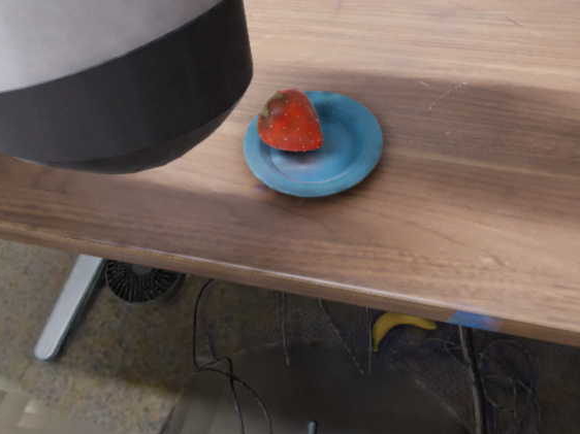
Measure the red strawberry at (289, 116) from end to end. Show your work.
Actual size ≈ 4.2 cm
Edge pixels: (289, 88), (289, 150)
Size in pixels = 150 − 88 = 62 px
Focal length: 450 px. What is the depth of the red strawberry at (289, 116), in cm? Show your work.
Depth = focal length × actual size / size in pixels = 450 × 4.2 / 62 = 30.5 cm
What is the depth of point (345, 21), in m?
0.416
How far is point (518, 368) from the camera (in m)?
1.084
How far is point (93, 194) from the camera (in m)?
0.319
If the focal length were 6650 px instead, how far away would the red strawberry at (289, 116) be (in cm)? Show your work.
Depth = focal length × actual size / size in pixels = 6650 × 4.2 / 62 = 450.5 cm
